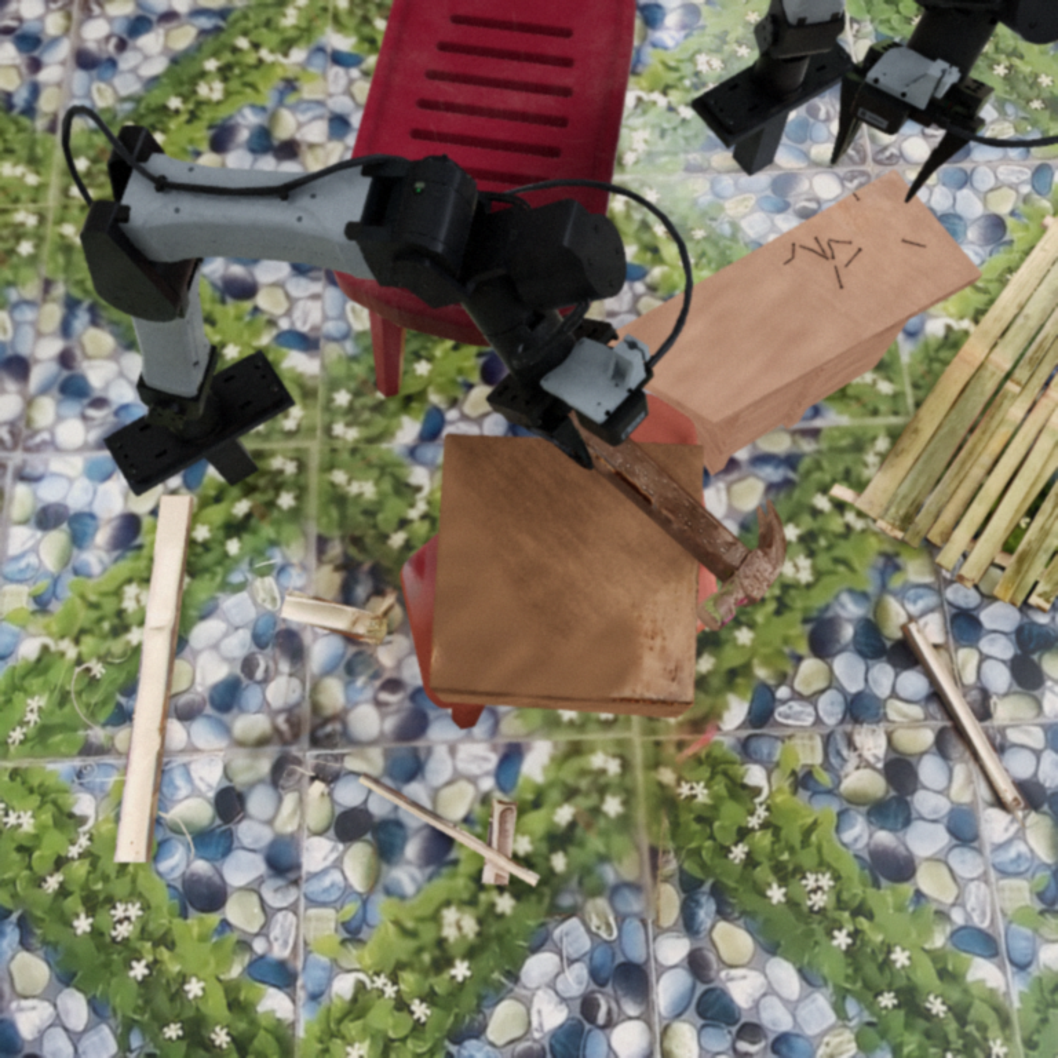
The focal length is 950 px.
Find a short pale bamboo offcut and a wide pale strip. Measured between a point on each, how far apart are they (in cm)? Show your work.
Short pale bamboo offcut: at (347, 615), depth ≈ 118.8 cm
Wide pale strip: at (157, 616), depth ≈ 119.0 cm
Offset across the image ≈ 23.7 cm
Depth offset = 119.0 - 118.8 = 0.2 cm
Straight-line distance = sqrt(offset across the image^2 + depth offset^2) = sqrt(23.7^2 + 0.2^2) = 23.7 cm
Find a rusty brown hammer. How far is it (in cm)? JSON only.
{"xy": [733, 564], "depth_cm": 79.8}
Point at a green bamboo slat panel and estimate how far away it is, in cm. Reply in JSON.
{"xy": [1029, 486], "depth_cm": 122.6}
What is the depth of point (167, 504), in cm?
123.4
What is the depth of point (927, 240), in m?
1.099
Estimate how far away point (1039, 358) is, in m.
1.276
